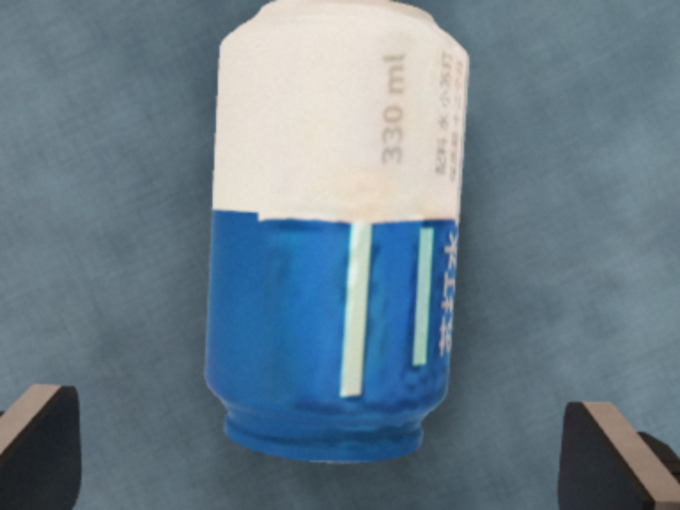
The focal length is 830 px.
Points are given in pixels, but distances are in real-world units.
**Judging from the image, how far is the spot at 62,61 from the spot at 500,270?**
about 150 mm

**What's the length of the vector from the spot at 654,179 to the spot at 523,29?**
about 61 mm

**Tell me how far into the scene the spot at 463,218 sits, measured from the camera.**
about 258 mm

